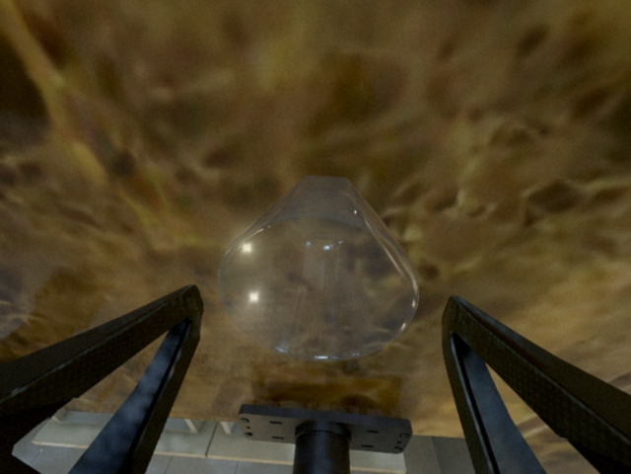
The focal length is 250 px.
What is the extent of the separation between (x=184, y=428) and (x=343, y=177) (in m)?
0.668

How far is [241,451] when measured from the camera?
1.673 feet

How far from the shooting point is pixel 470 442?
0.072 m

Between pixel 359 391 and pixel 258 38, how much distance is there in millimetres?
340

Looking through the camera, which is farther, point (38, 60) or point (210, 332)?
point (210, 332)

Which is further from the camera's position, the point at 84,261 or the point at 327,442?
the point at 327,442

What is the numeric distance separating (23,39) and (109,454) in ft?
0.675

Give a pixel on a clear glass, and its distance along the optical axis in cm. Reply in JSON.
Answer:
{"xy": [336, 245], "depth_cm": 16.8}

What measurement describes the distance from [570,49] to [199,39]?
185 mm

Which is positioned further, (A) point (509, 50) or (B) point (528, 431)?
(B) point (528, 431)

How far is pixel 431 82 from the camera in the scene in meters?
0.130

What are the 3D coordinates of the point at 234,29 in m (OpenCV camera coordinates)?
(-0.041, -0.105, 0.124)

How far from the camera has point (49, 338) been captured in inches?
11.00

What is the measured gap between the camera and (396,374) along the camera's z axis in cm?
26.9

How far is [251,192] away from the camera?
0.169 metres

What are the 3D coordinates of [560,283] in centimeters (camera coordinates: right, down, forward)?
(19.1, 3.6, 19.1)

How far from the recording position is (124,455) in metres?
0.068

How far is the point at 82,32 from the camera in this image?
129 millimetres
